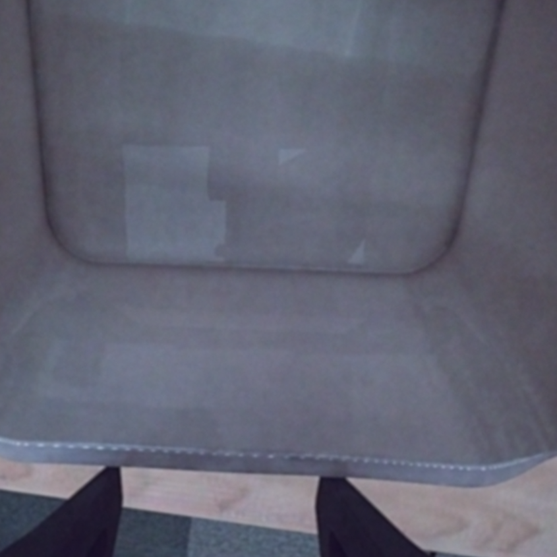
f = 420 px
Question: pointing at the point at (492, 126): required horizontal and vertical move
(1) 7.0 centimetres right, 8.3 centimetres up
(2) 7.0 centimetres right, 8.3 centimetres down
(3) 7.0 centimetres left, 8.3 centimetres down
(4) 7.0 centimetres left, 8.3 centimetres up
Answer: (1) 7.0 centimetres right, 8.3 centimetres up

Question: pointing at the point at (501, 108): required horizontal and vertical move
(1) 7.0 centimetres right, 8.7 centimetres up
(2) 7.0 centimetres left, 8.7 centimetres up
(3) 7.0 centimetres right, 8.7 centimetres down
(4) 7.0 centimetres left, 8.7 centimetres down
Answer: (1) 7.0 centimetres right, 8.7 centimetres up

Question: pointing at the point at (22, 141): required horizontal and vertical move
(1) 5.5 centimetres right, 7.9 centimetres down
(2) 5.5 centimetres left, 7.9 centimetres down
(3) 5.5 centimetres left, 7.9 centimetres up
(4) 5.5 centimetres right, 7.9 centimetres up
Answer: (3) 5.5 centimetres left, 7.9 centimetres up

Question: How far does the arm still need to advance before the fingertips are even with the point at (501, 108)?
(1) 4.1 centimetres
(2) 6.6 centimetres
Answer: (1) 4.1 centimetres

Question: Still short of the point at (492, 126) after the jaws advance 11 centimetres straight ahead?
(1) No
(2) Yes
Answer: (1) No

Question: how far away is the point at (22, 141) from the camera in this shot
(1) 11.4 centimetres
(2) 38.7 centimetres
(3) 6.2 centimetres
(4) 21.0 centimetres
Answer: (1) 11.4 centimetres

